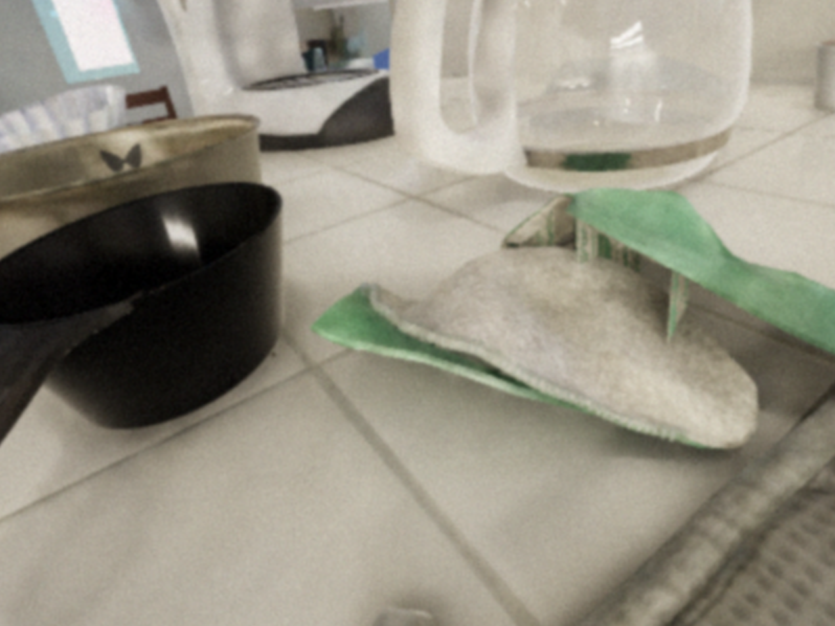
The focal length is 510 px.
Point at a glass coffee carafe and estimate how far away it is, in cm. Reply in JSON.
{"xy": [572, 80], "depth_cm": 23.1}
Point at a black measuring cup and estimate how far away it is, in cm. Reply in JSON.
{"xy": [145, 319], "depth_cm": 12.7}
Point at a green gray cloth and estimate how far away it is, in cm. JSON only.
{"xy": [670, 375], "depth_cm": 12.6}
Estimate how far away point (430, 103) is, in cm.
22.8
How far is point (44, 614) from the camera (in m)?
0.104
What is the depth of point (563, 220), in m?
0.175
